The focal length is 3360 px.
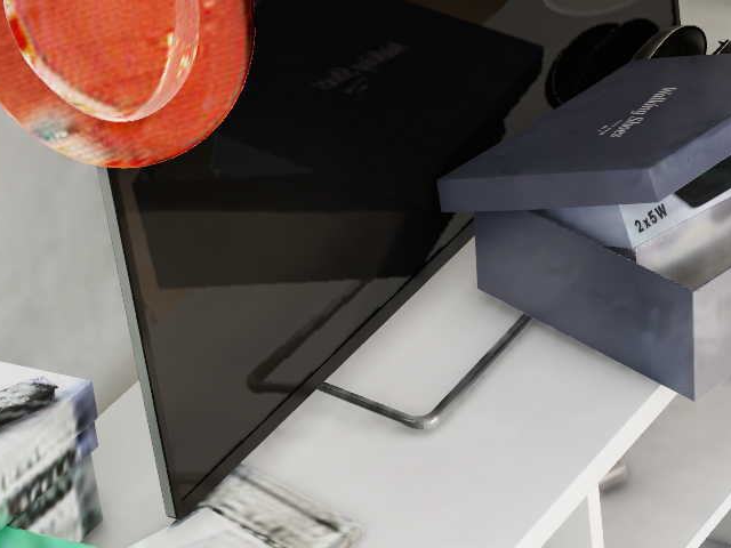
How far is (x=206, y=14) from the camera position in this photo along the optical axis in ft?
8.679

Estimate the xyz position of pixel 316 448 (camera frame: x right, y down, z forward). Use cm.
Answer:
(-4.4, 15.7, 302.0)

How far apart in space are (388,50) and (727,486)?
1.841 ft

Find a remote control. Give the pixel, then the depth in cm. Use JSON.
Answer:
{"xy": [31, 394], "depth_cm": 284.6}

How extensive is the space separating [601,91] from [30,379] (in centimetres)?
70.3

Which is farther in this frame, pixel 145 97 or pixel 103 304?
pixel 103 304

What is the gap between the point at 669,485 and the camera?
3.254 meters

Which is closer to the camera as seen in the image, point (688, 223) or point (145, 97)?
point (145, 97)

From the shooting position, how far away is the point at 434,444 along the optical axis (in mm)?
3004

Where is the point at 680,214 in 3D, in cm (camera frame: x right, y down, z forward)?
(28.5, -5.4, 303.9)

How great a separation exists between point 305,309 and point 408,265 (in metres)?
0.175

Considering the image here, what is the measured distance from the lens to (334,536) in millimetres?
2887

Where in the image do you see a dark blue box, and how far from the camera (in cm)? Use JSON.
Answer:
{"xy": [651, 343], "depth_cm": 302.9}

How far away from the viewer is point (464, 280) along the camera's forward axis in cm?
323.3

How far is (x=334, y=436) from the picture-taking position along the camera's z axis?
303.2 centimetres

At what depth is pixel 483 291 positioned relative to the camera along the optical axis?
10.427 feet

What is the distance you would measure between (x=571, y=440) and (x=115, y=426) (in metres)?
0.424

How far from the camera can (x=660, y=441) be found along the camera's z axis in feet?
10.889
